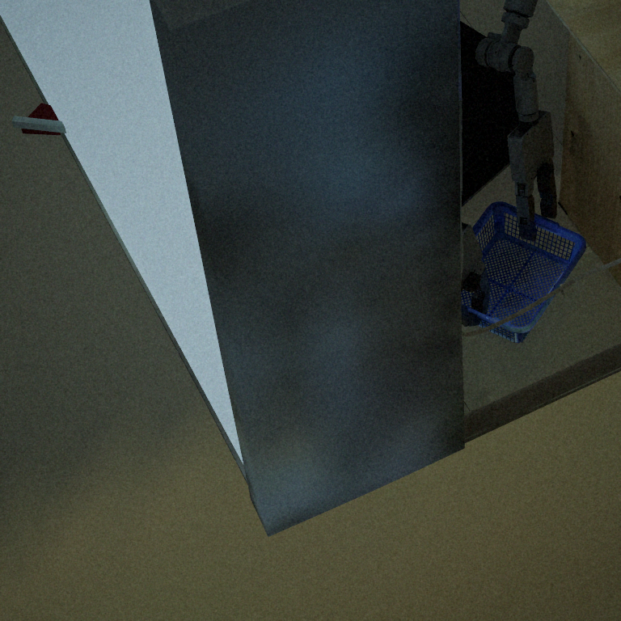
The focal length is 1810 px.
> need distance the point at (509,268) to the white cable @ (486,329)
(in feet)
They're about 2.0 ft apart.
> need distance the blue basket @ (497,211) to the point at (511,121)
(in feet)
They're about 0.7 ft apart.
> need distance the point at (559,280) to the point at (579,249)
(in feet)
They're about 0.4 ft apart.
